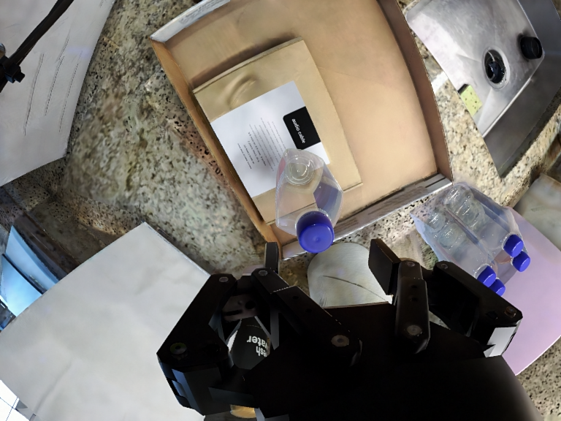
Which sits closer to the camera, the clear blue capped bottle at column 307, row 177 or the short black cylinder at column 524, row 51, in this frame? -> The clear blue capped bottle is in front.
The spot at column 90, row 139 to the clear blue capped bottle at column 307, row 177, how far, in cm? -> Just about 39.2 cm.
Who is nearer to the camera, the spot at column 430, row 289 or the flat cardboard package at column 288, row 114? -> The spot at column 430, row 289 is the nearer one.
